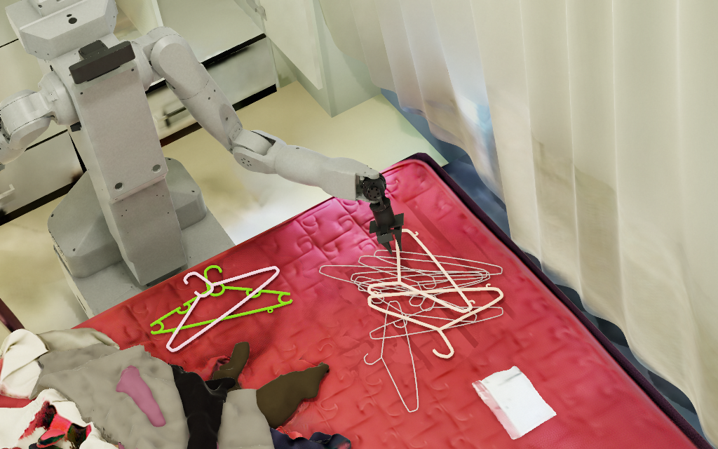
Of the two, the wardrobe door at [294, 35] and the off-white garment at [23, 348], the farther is the wardrobe door.
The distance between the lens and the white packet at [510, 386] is 3.68 m.
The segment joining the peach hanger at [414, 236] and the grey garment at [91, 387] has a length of 1.04 m.
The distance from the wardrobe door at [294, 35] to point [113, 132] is 1.18 m.
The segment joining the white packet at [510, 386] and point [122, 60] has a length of 1.34 m.
